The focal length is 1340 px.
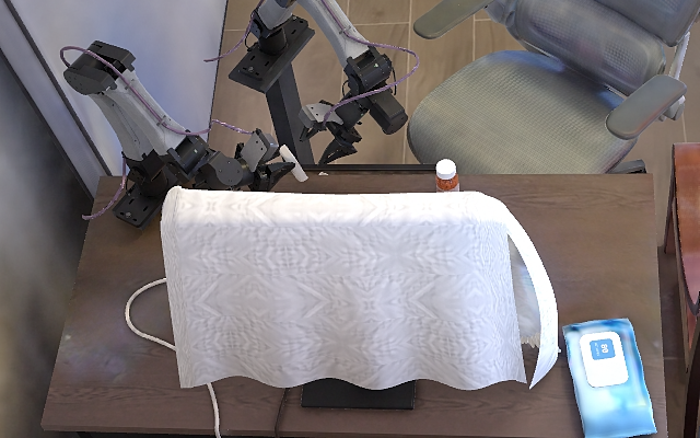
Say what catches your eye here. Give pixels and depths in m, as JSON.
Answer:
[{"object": "white fringed cloth", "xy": [357, 318], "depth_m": 2.390}, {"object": "blue white wipes pack", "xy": [623, 389], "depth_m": 2.476}, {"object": "small white remote control", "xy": [288, 154], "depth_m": 2.738}]

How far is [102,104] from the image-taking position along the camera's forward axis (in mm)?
2657

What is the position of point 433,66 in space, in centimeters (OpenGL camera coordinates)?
(25.3, 46.2, -404.7)

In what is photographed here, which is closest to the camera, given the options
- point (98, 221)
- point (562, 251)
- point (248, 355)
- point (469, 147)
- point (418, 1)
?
point (248, 355)

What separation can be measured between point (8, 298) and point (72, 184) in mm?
519

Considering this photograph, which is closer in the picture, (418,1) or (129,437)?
(129,437)

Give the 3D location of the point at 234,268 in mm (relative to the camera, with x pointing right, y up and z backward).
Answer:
(-203, -88, -2355)

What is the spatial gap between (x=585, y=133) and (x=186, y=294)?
128.0 cm

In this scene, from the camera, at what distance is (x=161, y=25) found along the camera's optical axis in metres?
3.616

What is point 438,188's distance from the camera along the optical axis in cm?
279.5

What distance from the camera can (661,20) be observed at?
3.183 metres

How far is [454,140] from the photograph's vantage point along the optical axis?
3296mm

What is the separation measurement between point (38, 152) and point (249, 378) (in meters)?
0.929

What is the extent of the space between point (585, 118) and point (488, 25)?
0.889 m

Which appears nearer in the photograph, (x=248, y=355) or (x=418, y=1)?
(x=248, y=355)

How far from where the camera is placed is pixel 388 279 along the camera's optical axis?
232.9 centimetres

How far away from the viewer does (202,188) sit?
2665 millimetres

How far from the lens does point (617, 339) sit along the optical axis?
2534mm
